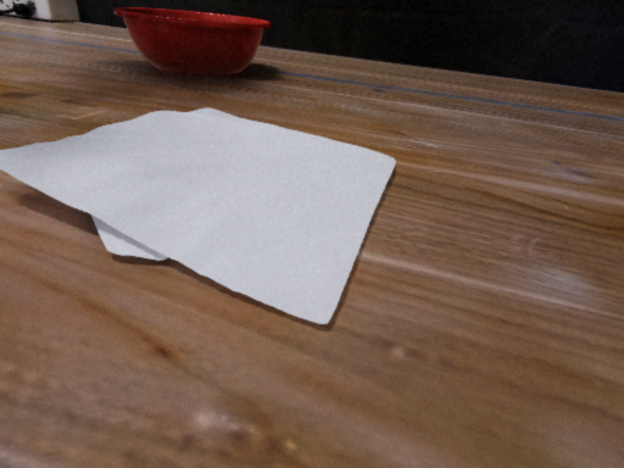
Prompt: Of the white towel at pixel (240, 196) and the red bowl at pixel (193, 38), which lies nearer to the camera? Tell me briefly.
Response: The closer one is the white towel.

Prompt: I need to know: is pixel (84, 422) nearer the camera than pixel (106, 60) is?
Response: yes

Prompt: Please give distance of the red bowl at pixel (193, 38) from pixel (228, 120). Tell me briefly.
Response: roughly 0.187 m

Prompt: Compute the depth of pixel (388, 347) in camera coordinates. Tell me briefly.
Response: About 0.102 m from the camera.

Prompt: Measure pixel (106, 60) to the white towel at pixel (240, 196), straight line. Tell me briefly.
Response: About 0.400 m.

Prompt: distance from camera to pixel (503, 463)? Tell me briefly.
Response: 0.078 m from the camera.

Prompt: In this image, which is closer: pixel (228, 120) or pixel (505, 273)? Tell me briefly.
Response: Pixel (505, 273) is closer to the camera.

